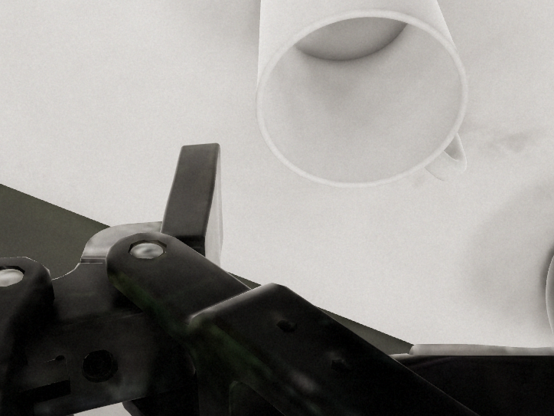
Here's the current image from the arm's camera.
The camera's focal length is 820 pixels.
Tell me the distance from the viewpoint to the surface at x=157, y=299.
roughly 10.3 centimetres

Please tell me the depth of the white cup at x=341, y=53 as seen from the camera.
roughly 34.3 centimetres

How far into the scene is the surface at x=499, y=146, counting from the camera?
roughly 38.3 centimetres

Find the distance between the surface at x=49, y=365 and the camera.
roughly 11.1 centimetres

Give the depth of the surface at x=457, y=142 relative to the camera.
roughly 31.9 centimetres

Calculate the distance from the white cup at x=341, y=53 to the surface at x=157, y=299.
roughly 25.5 centimetres

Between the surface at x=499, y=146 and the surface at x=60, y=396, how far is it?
roughly 30.6 centimetres

